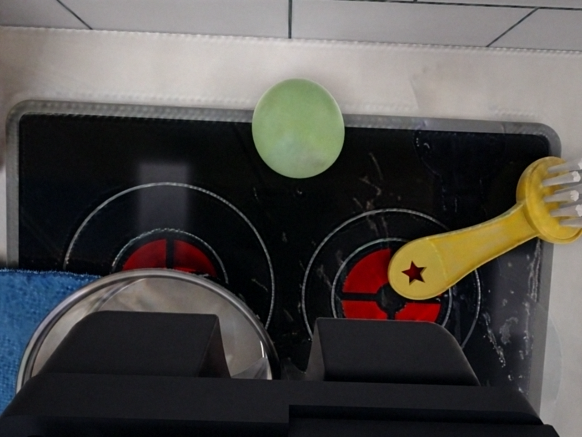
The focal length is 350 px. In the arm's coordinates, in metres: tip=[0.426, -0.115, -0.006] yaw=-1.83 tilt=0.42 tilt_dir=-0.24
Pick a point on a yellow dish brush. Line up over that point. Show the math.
Yellow dish brush: at (557, 191)
Where the gripper would land: (275, 342)
Offset right in the picture ≈ 0.127 m
Offset up in the picture ≈ 0.082 m
Picture right, in the arm's axes = (cos(yaw), sin(yaw)) = (cos(-1.83), sin(-1.83)) = (-0.256, -0.967)
Picture up, in the arm's axes = (-sin(yaw), cos(yaw)) = (0.967, -0.256)
Move = offset right · picture right + offset up · picture up = 0.127 · (-0.256, -0.967) + 0.082 · (0.967, -0.256) = (0.047, -0.144) m
Target = tip + move = (0.426, -0.115) + (0.047, -0.144) = (0.473, -0.259) m
Length of the move = √(0.047² + (-0.144)²) = 0.151 m
Already lined up (within 0.02 m)? 0.151 ≥ 0.02, so no
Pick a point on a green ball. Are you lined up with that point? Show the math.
Green ball: at (309, 144)
Where the gripper would land: (275, 342)
Offset right in the picture ≈ 0.011 m
Offset up in the picture ≈ 0.096 m
Picture right, in the arm's axes = (cos(yaw), sin(yaw)) = (cos(-1.83), sin(-1.83)) = (-0.256, -0.967)
Picture up, in the arm's axes = (-sin(yaw), cos(yaw)) = (0.967, -0.256)
Move = offset right · picture right + offset up · picture up = 0.011 · (-0.256, -0.967) + 0.096 · (0.967, -0.256) = (0.090, -0.035) m
Target = tip + move = (0.426, -0.115) + (0.090, -0.035) = (0.516, -0.150) m
Length of the move = √(0.090² + (-0.035)²) = 0.097 m
Lined up (within 0.02 m)? 0.097 ≥ 0.02, so no
